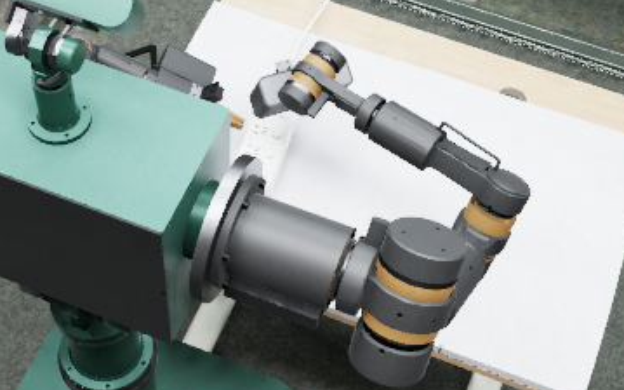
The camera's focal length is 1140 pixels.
(1) Is the point at 141,272 in front of the point at 595,218, as seen from the camera?
Solution: yes
(2) depth of the point at 298,68
Answer in centimetres. No need to be exact.
Solution: 156 centimetres
(3) From where this photo was taken, how far away is the point at 574,375 in centimetres? No need to be exact.
Solution: 169 centimetres
(4) For this image, determine the depth of the point at 221,42. Answer in centimetres. No need to be exact.
Solution: 201 centimetres
(5) Tell me how far into the scene the point at 254,251 sits, measured from the camera. Answer in centimetres. No need to be exact.
Solution: 117 centimetres
(6) What is the depth value of the point at 381,225 in centimetres? No need to be exact.
Solution: 117 centimetres
